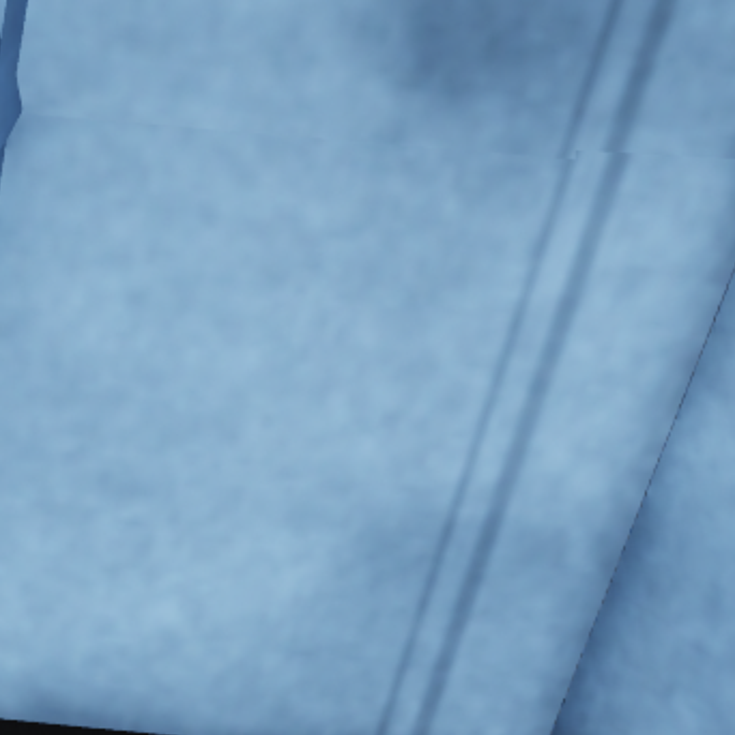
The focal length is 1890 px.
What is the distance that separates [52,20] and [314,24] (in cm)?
2.1

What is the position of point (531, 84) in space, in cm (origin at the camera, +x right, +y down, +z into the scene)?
(1.4, -2.4, 16.1)

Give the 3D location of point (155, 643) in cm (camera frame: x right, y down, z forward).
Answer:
(-2.1, 2.8, 18.7)

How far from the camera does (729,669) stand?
0.634ft

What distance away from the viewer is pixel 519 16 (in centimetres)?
15.8

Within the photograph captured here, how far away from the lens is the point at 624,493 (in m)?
0.185

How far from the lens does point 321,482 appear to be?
0.590 feet

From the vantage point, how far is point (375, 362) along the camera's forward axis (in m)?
0.173

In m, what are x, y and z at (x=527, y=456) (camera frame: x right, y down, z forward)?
(0.015, 0.009, 0.182)

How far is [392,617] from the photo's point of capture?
0.622ft

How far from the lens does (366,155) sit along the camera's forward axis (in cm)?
16.2

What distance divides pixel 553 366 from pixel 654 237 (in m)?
0.015

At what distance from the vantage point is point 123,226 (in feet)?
0.533

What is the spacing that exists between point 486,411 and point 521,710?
3.8 cm

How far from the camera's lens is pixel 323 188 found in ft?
0.536

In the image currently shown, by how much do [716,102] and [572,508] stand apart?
0.043m
